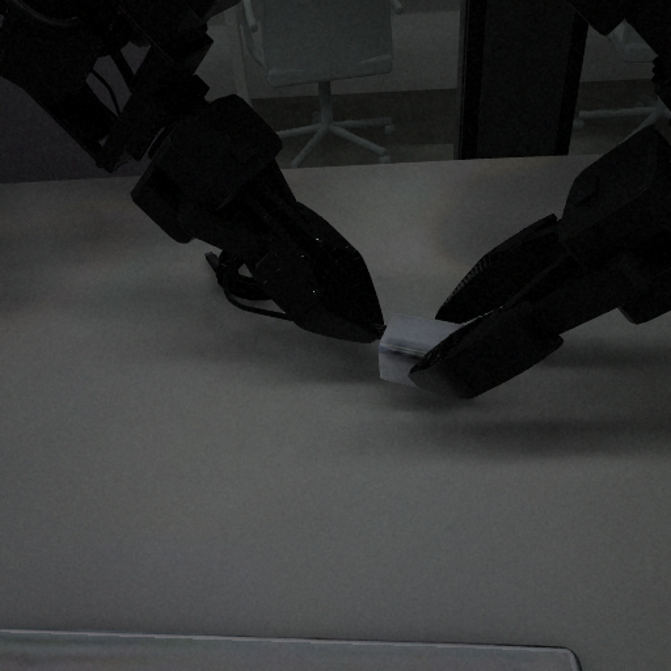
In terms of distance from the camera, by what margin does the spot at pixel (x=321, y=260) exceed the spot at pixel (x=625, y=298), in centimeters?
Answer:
13.5
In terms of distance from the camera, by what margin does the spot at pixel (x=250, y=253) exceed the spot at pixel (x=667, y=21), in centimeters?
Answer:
14.7
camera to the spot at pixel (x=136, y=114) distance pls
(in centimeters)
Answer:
36.1
